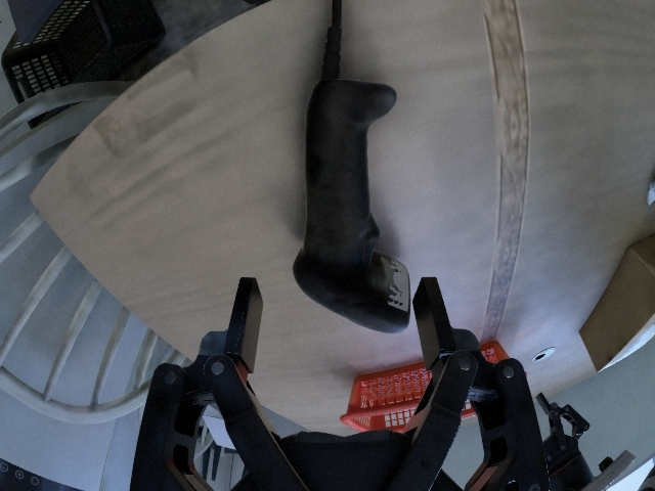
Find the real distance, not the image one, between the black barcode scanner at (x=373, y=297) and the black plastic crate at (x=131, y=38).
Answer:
87.4 cm
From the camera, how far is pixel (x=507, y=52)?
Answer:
12.4 cm
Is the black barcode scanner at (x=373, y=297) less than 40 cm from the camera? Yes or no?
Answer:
Yes
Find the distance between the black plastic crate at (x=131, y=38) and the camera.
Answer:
48.8 cm
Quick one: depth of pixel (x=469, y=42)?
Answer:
12.4 cm
